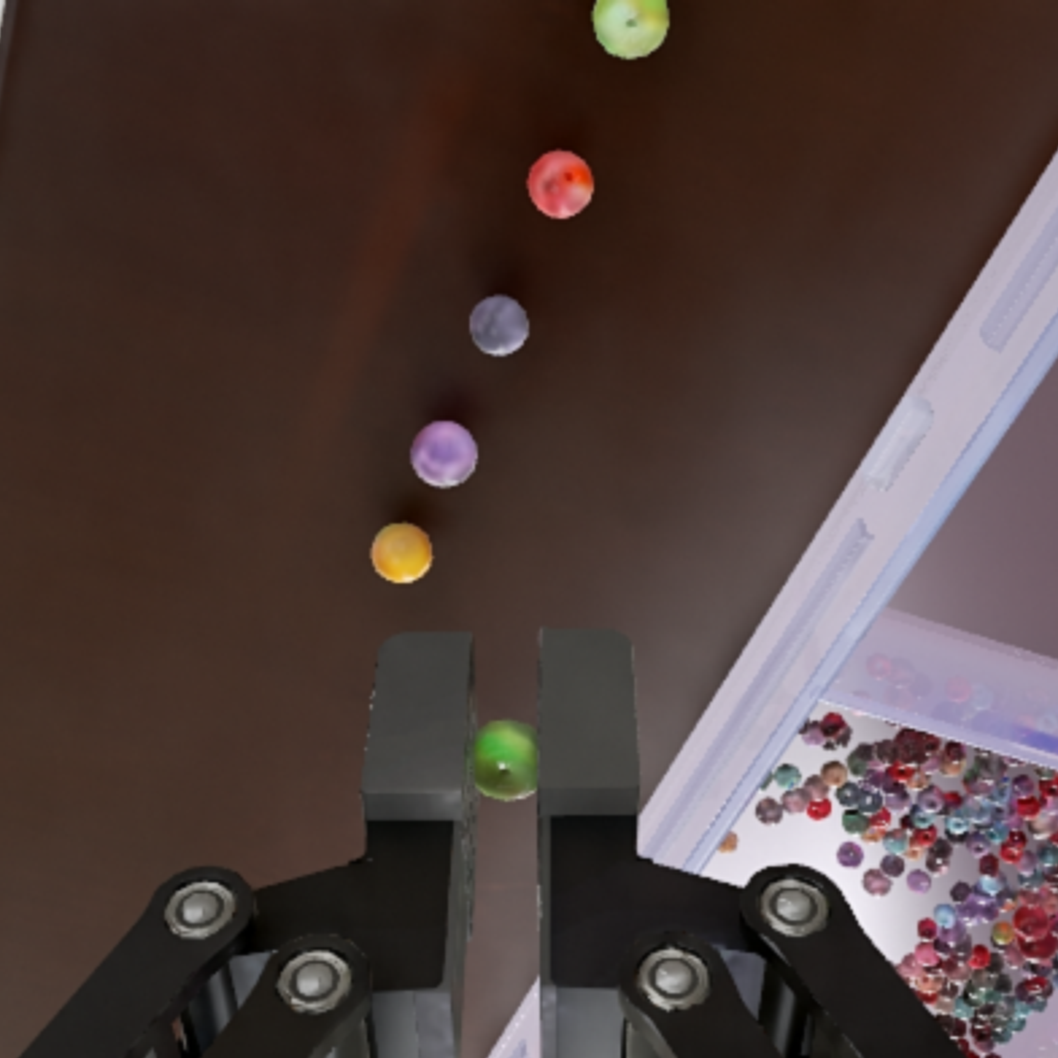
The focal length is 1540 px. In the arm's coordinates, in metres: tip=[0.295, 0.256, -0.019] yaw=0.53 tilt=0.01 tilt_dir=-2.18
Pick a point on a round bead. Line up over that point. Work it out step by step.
Round bead: pixel (551, 179)
Going straight down, the gripper lands at: (520, 465)
Offset right in the picture ≈ 0.003 m
Offset up in the picture ≈ 0.035 m
Picture right, in the arm's axes = (cos(yaw), sin(yaw)) = (cos(0.53), sin(0.53)) = (0.863, 0.506)
Picture up, in the arm's axes = (-sin(yaw), cos(yaw)) = (-0.506, 0.863)
Move = offset right * picture right + offset up * picture up = 0.003 * (0.863, 0.506) + 0.035 * (-0.506, 0.863) = (-0.015, 0.032) m
Target = tip + move = (0.295, 0.256) + (-0.015, 0.032) = (0.280, 0.288) m
Length of the move = sqrt((-0.015)^2 + 0.032^2) = 0.035 m
Lined up to begin with (within 0.02 m)? 0.035 >= 0.02, so no
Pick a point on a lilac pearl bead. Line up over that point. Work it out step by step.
Lilac pearl bead: pixel (441, 443)
Going straight down, the gripper lands at: (520, 465)
Offset right in the picture ≈ -0.008 m
Offset up in the picture ≈ 0.007 m
Picture right, in the arm's axes = (cos(yaw), sin(yaw)) = (cos(0.53), sin(0.53)) = (0.863, 0.506)
Picture up, in the arm's axes = (-sin(yaw), cos(yaw)) = (-0.506, 0.863)
Move = offset right * picture right + offset up * picture up = -0.008 * (0.863, 0.506) + 0.007 * (-0.506, 0.863) = (-0.010, 0.002) m
Target = tip + move = (0.295, 0.256) + (-0.010, 0.002) = (0.285, 0.258) m
Length of the move = sqrt((-0.010)^2 + 0.002^2) = 0.010 m
Lined up to begin with (within 0.02 m)? 0.010 < 0.02, so yes
